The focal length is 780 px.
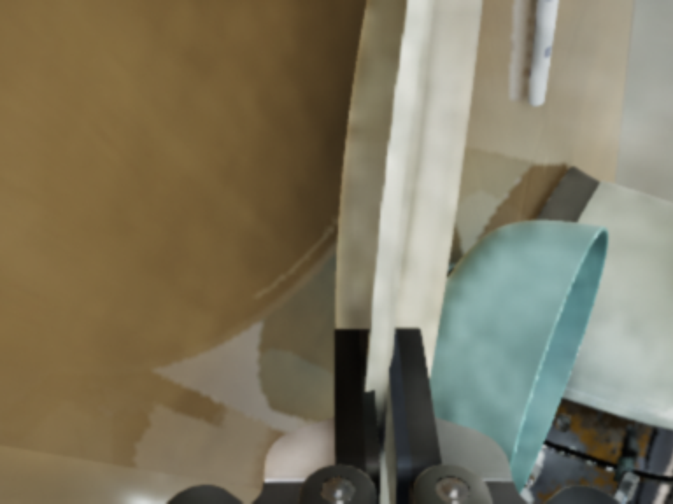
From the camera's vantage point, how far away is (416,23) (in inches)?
5.01

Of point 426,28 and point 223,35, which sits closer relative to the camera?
point 426,28

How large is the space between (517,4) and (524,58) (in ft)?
0.171

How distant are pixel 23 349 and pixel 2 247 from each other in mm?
25

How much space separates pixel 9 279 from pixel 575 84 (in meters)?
0.546

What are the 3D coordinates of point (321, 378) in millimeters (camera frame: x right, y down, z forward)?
(-6, 52, 320)

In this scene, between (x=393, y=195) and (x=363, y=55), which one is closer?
(x=393, y=195)

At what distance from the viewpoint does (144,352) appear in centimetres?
20.0

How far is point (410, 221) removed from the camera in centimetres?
31.4

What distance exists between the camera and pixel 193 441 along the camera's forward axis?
23.9cm

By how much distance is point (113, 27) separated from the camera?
0.509 feet

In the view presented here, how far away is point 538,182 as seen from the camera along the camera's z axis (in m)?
0.608

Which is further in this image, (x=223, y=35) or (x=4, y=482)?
(x=223, y=35)

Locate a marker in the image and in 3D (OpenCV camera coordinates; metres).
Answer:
(537, 91), at (0.120, -0.096, 0.471)

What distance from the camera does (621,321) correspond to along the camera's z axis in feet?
1.825

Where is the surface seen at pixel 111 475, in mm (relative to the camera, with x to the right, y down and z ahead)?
(-59, 58, 204)

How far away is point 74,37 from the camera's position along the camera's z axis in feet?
0.482
